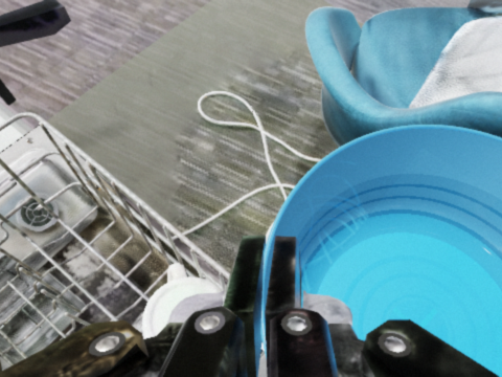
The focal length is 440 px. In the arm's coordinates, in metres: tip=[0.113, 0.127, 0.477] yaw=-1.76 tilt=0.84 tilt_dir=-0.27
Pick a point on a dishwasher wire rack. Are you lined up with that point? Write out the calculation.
Dishwasher wire rack: pixel (123, 187)
Spot straight below the gripper: (258, 374)
Offset right in the picture ≈ -0.123 m
Offset up in the picture ≈ 0.132 m
Picture right, in the arm's axes = (cos(yaw), sin(yaw)) = (cos(-1.76), sin(-1.76)) = (-0.188, -0.982)
Picture up, in the arm's axes = (-sin(yaw), cos(yaw)) = (0.982, -0.188)
Move = offset right × picture right + offset up × picture up = -0.123 × (-0.188, -0.982) + 0.132 × (0.982, -0.188) = (0.153, 0.096) m
Target = tip + move = (0.113, 0.127) + (0.153, 0.096) = (0.266, 0.223) m
Length of the move = √(0.153² + 0.096²) = 0.181 m
Lined up (within 0.02 m)? 0.181 ≥ 0.02, so no
